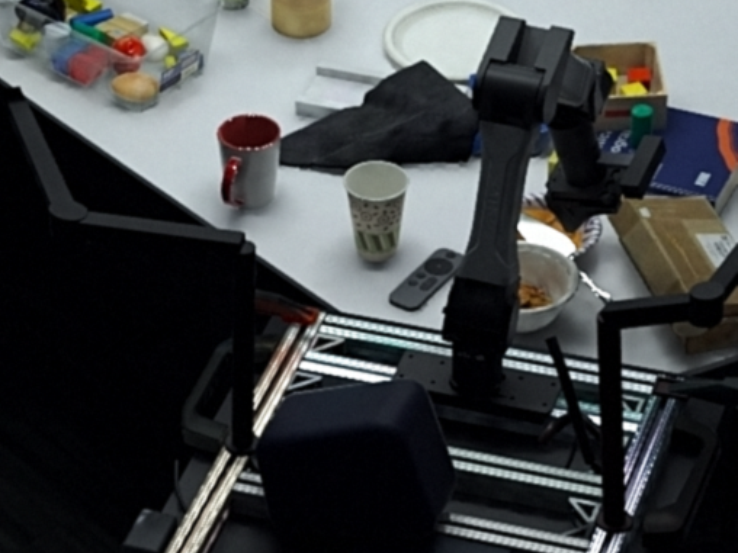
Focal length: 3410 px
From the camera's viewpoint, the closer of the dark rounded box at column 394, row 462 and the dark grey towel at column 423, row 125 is the dark rounded box.
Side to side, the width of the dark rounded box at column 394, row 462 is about 0.2 metres.
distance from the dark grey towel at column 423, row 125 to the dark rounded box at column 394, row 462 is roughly 1.0 metres
